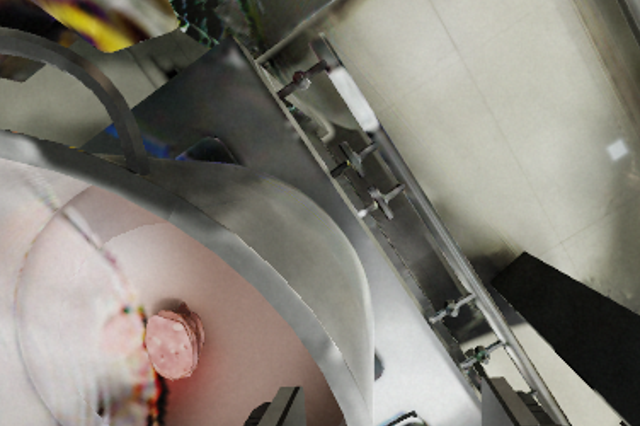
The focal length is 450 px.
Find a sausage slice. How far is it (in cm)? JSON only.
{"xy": [164, 350], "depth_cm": 39.9}
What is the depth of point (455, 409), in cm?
56.8
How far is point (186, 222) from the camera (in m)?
0.183
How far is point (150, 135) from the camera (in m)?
0.485
